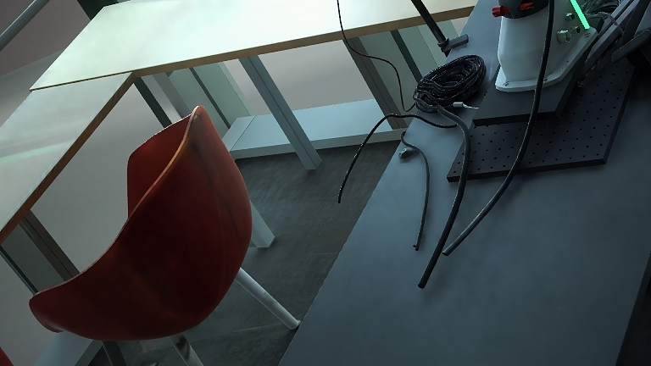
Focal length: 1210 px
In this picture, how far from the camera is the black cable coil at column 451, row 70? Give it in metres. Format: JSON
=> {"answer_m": 2.51}
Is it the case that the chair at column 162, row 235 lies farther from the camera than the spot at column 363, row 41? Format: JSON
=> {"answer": false}
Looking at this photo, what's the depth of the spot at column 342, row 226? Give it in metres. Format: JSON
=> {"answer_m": 3.77}
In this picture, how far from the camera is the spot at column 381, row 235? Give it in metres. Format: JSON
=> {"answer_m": 2.20}
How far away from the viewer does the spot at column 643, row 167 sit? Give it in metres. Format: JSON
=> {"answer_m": 2.00}
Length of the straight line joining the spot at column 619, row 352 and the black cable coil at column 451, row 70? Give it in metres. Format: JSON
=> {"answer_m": 0.94}
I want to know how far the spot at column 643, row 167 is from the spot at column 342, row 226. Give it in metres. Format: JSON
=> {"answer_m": 1.84}
